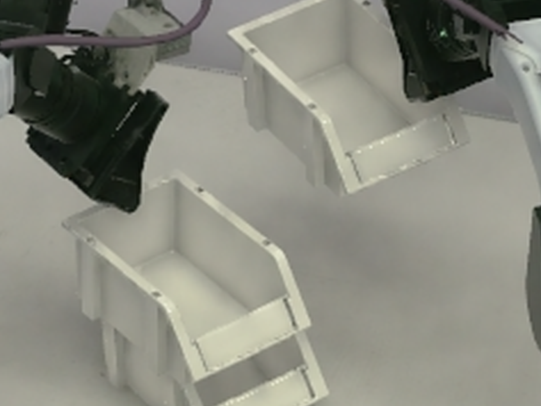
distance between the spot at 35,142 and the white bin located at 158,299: 0.17 m
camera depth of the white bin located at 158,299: 3.87 m
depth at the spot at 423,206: 4.21 m
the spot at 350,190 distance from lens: 3.88 m
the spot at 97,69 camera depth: 3.89 m
